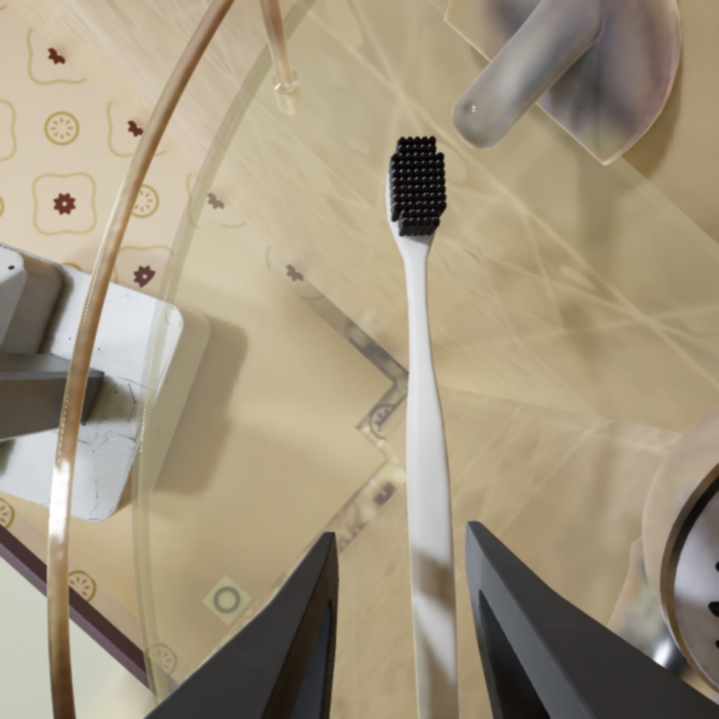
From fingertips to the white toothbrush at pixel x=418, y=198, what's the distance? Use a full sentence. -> The gap between the jaw tips and the white toothbrush is about 0.090 m.
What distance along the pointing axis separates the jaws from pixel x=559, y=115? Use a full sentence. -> The along-axis distance from the fingertips to pixel x=559, y=115 works out to 0.065 m.
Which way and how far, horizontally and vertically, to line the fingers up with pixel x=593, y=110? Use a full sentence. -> You point straight at pixel x=593, y=110 after moving 0.053 m to the right and 0.104 m up.
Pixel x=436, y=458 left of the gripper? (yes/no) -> No
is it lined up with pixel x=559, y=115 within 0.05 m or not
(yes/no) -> No
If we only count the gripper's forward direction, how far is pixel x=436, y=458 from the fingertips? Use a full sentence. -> Along the tool axis, pixel x=436, y=458 sits beyond the tool tip by 0.017 m.
